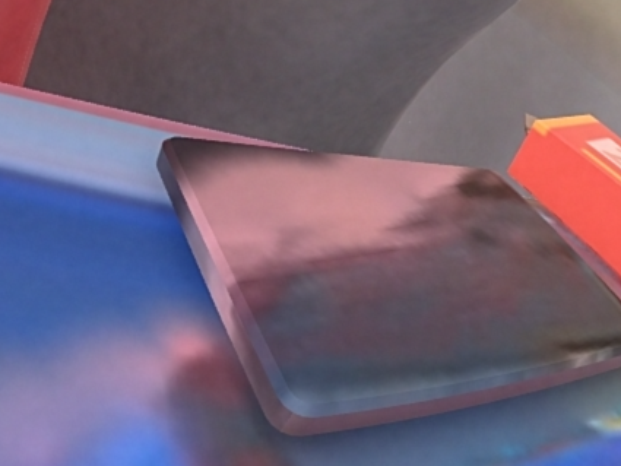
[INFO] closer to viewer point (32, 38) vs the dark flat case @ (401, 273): The dark flat case @ (401, 273)
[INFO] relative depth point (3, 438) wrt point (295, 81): -15.0 in
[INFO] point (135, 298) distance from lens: 5.8 in
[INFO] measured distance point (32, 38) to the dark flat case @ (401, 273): 16.9 in
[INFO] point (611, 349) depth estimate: 7.2 in
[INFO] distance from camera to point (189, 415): 5.1 in
